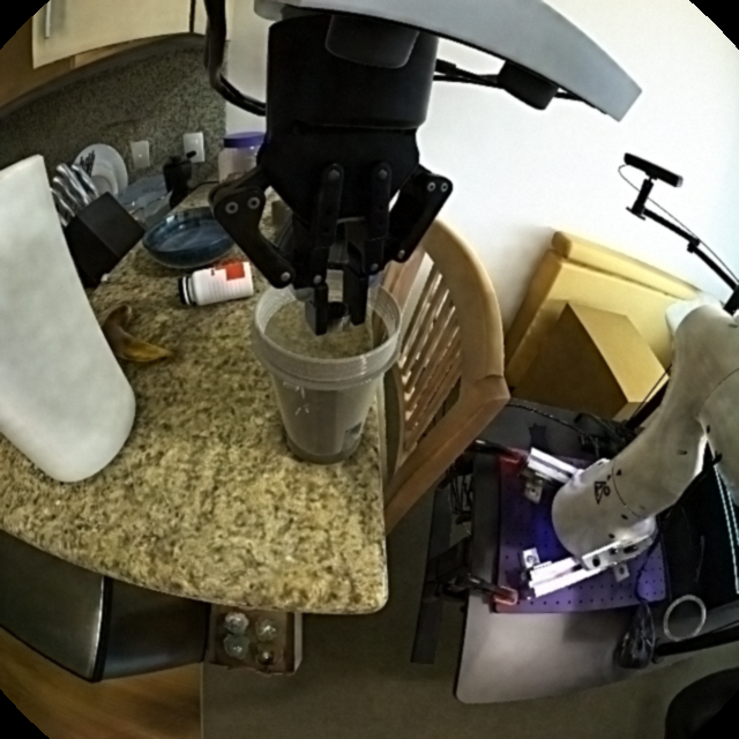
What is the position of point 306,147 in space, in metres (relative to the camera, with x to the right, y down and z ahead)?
(-0.027, -0.096, 0.121)

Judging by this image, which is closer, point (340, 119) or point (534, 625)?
point (340, 119)

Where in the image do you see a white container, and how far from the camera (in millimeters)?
[214, 288], 417 millimeters

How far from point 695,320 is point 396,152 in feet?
1.25

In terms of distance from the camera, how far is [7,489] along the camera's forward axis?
20.5cm

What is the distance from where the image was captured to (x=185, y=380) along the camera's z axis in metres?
0.35

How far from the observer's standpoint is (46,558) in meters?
0.37

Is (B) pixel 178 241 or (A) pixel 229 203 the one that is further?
(B) pixel 178 241

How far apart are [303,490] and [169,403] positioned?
18.1cm

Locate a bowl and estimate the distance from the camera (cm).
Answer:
(170, 237), 53.1 cm

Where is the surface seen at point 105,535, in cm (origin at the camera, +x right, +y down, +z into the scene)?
(-24.5, 15.4, 21.8)

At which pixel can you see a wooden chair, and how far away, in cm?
[484, 329], 37.2 cm

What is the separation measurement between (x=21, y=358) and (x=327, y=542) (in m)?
0.28

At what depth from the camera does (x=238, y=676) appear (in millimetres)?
717

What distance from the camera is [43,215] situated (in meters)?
0.14

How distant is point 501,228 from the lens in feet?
3.94

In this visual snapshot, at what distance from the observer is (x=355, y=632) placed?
890 mm

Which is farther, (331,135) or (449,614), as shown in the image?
(449,614)

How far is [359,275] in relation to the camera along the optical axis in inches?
7.63

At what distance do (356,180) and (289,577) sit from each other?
0.923 feet
